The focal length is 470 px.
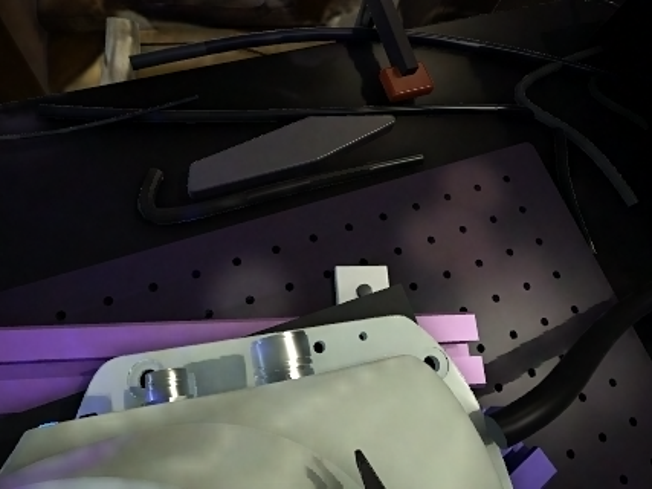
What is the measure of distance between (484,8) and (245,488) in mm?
706

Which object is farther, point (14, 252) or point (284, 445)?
point (14, 252)

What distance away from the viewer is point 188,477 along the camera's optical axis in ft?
0.285

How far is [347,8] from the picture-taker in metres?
0.740

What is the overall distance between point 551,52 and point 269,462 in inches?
16.91

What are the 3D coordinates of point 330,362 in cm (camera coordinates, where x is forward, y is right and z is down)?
(22.1, 0.2, 5.6)

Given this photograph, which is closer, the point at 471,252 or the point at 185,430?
the point at 185,430

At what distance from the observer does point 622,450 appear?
0.292 meters

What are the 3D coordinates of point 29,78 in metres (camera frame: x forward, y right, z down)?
(0.622, -0.394, -0.221)

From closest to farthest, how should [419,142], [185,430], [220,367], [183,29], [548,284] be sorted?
[185,430] → [220,367] → [548,284] → [419,142] → [183,29]

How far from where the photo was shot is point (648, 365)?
1.031 feet

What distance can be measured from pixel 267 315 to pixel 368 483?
192mm

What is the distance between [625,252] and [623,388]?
0.105 metres

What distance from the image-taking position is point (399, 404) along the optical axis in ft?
0.501

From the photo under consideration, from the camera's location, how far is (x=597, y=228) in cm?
35.8

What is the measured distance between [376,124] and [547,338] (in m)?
0.185

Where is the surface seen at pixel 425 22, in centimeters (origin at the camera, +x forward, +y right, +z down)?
(68.4, 14.4, -32.3)

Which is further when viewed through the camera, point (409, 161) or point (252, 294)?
point (409, 161)

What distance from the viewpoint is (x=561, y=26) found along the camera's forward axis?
0.423 m

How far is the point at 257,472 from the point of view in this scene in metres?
0.096

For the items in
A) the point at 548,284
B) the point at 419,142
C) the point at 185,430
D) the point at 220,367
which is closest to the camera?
the point at 185,430

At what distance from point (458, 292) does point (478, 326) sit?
24 mm

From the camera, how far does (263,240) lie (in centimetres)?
29.6
